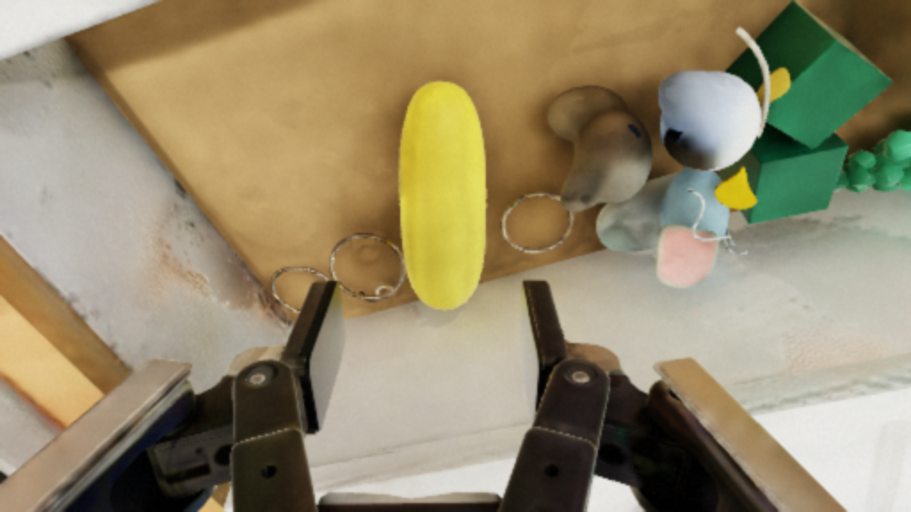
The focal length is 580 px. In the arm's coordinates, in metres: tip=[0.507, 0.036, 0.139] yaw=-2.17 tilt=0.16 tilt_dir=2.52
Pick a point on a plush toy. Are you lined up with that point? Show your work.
Plush toy: at (698, 118)
Spot straight below the gripper: (436, 216)
Error right in the image ≈ 0.077 m
Error up in the image ≈ 0.039 m
Image right, in the arm's axes = (cos(yaw), sin(yaw)) = (cos(-2.17), sin(-2.17)) = (-0.564, -0.826)
Image up, in the arm's axes = (-sin(yaw), cos(yaw)) = (0.826, -0.564)
Move = error right × image right + error up × image up = 0.077 × (-0.564, -0.826) + 0.039 × (0.826, -0.564) = (-0.011, -0.086) m
Goal = tip + move = (0.507, 0.036) + (-0.011, -0.086) = (0.496, -0.050) m
Length of the move = √((-0.011)² + (-0.086)²) = 0.087 m
Lined up (within 0.02 m)? 0.087 ≥ 0.02, so no
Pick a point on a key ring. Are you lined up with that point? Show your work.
Key ring: at (378, 296)
Spot straight below the gripper: (436, 216)
Error right in the image ≈ -0.028 m
Error up in the image ≈ -0.062 m
Image right, in the arm's axes = (cos(yaw), sin(yaw)) = (cos(-2.17), sin(-2.17)) = (-0.564, -0.826)
Image up, in the arm's axes = (-sin(yaw), cos(yaw)) = (0.826, -0.564)
Move = error right × image right + error up × image up = -0.028 × (-0.564, -0.826) + (-0.062) × (0.826, -0.564) = (-0.035, 0.058) m
Goal = tip + move = (0.507, 0.036) + (-0.035, 0.058) = (0.472, 0.094) m
Length of the move = √((-0.035)² + 0.058²) = 0.068 m
Lined up (within 0.02 m)? 0.068 ≥ 0.02, so no
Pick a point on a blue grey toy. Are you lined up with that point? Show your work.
Blue grey toy: at (671, 200)
Spot straight below the gripper: (436, 216)
Error right in the image ≈ 0.081 m
Error up in the image ≈ 0.003 m
Image right, in the arm's axes = (cos(yaw), sin(yaw)) = (cos(-2.17), sin(-2.17)) = (-0.564, -0.826)
Image up, in the arm's axes = (-sin(yaw), cos(yaw)) = (0.826, -0.564)
Move = error right × image right + error up × image up = 0.081 × (-0.564, -0.826) + 0.003 × (0.826, -0.564) = (-0.043, -0.069) m
Goal = tip + move = (0.507, 0.036) + (-0.043, -0.069) = (0.464, -0.033) m
Length of the move = √((-0.043)² + (-0.069)²) = 0.081 m
Lined up (within 0.02 m)? 0.081 ≥ 0.02, so no
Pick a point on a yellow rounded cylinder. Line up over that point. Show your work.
Yellow rounded cylinder: at (429, 144)
Spot straight below the gripper: (436, 216)
Error right in the image ≈ -0.002 m
Error up in the image ≈ 0.025 m
Image right, in the arm's axes = (cos(yaw), sin(yaw)) = (cos(-2.17), sin(-2.17)) = (-0.564, -0.826)
Image up, in the arm's axes = (-sin(yaw), cos(yaw)) = (0.826, -0.564)
Move = error right × image right + error up × image up = -0.002 × (-0.564, -0.826) + 0.025 × (0.826, -0.564) = (0.022, -0.012) m
Goal = tip + move = (0.507, 0.036) + (0.022, -0.012) = (0.529, 0.024) m
Length of the move = √(0.022² + (-0.012)²) = 0.025 m
Lined up already (within 0.02 m)? 0.025 ≥ 0.02, so no
